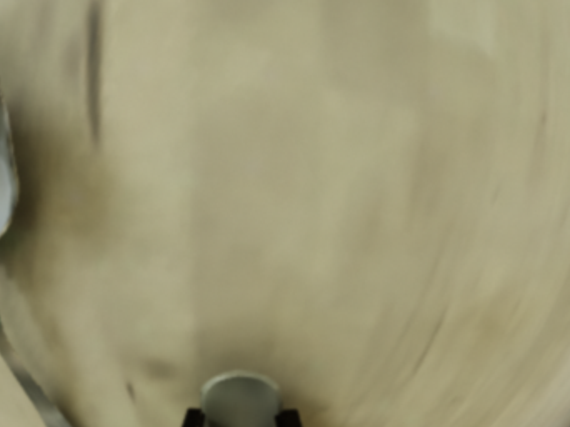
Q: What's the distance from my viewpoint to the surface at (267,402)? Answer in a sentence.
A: The z-distance from the camera to the surface at (267,402) is 6 cm.
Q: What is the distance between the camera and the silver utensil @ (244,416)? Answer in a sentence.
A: The camera's distance to the silver utensil @ (244,416) comes out to 6 cm.
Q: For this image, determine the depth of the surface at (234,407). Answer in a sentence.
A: The scene depth at the surface at (234,407) is 6 cm.
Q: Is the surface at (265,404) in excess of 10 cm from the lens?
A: No
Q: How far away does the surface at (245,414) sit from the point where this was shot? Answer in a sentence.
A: Seen from the camera, the surface at (245,414) lies at a depth of 6 cm.
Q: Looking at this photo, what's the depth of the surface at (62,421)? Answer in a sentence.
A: The scene depth at the surface at (62,421) is 7 cm.
